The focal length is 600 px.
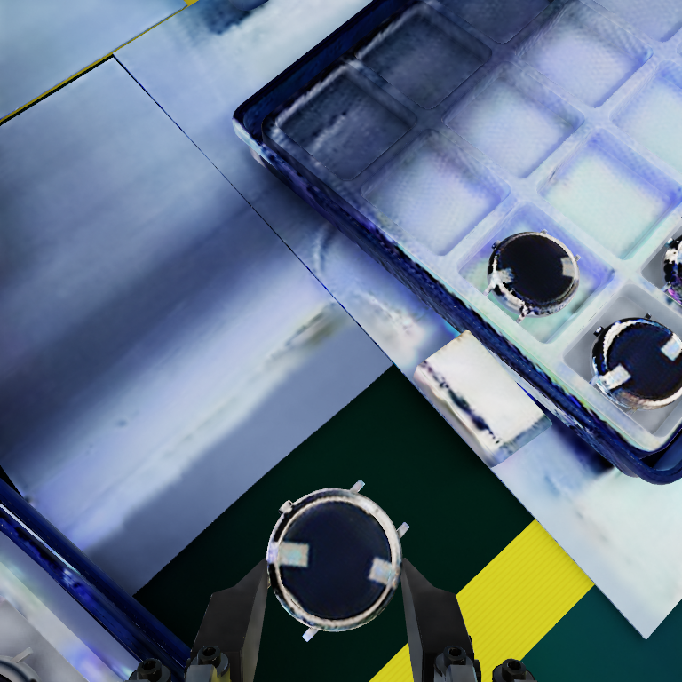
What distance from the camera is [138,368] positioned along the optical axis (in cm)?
31.1

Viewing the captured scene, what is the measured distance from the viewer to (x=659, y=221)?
1.049ft

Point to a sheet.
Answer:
[177,309]

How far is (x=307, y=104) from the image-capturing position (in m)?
0.347

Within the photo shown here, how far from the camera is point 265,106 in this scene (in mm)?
340

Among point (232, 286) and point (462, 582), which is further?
point (232, 286)

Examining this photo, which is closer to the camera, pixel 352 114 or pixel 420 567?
pixel 420 567

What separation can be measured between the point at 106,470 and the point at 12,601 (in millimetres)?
76

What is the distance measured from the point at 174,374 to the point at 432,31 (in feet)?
0.832

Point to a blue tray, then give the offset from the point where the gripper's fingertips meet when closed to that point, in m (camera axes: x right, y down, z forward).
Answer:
[91, 595], offset (-0.091, 0.019, 0.017)

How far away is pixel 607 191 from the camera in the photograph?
329 mm

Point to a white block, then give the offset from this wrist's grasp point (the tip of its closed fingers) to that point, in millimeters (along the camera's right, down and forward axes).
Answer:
[465,376], offset (61, -59, 76)

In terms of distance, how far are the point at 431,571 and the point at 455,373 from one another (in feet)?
0.305

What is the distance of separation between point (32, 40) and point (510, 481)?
15.27 inches

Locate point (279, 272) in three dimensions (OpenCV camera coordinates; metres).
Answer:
(-0.034, -0.037, 0.329)

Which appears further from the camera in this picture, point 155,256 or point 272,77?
point 272,77

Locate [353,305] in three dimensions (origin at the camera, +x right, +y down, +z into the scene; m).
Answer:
(0.007, -0.019, 0.322)

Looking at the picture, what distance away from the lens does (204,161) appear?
1.153 feet

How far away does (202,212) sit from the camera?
1.117 ft

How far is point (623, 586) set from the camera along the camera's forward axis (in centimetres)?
27.7
